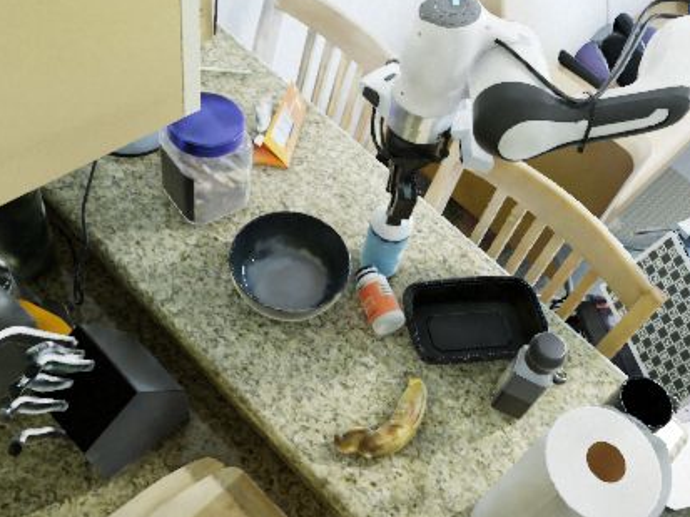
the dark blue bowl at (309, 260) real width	182 mm.
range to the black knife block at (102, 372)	915 mm.
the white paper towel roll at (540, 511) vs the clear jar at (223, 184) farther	The clear jar.
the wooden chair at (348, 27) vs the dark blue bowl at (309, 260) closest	The dark blue bowl.
